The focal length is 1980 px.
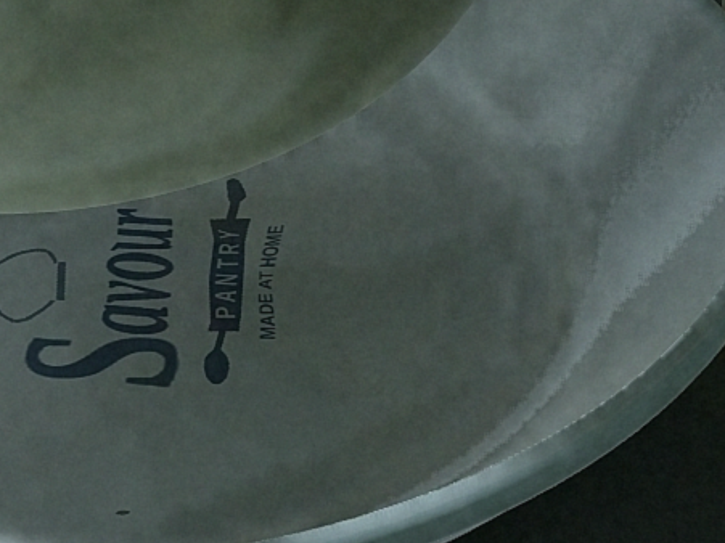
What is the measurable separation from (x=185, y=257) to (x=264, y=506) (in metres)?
0.061

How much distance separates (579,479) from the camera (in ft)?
0.937

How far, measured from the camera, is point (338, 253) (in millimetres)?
319

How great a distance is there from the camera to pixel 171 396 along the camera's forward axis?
29.0 cm

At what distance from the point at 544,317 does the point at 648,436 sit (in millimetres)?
24

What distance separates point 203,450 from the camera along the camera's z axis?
11.02 inches

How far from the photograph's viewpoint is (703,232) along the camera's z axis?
283mm

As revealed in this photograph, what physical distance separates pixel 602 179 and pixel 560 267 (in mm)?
18

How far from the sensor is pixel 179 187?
239mm

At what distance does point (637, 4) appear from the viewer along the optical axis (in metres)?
0.327

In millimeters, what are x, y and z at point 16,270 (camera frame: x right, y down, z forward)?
(-55, 0, 316)

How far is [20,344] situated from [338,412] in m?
0.051

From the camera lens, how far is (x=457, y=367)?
0.964 feet

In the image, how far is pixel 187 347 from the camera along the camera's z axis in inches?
11.77

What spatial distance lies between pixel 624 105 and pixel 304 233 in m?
0.055

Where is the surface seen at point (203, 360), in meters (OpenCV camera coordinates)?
(-0.024, 0.013, 0.296)

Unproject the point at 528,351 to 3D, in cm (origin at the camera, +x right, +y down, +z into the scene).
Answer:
(2.4, 1.2, 29.4)
